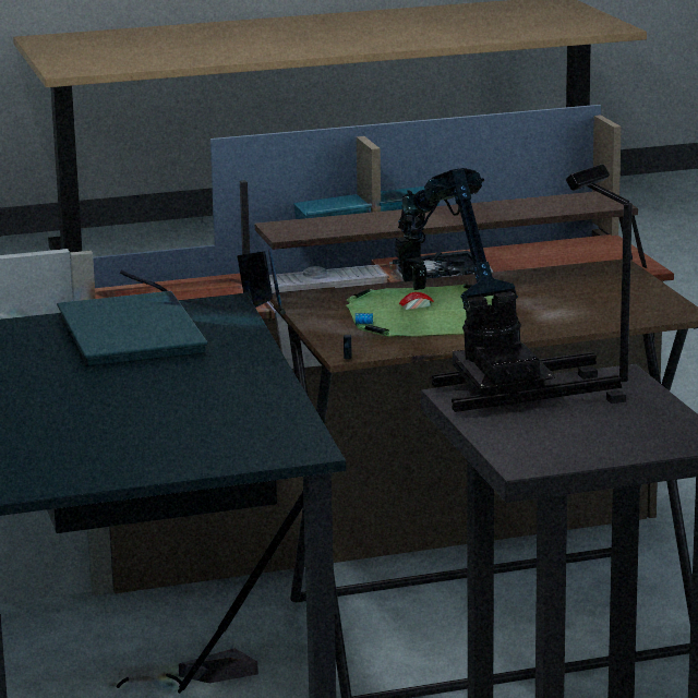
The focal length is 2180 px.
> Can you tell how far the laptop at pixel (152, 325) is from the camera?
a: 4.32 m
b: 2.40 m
a
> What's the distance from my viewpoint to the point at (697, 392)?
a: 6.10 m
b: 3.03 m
a
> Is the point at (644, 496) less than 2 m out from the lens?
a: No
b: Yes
a
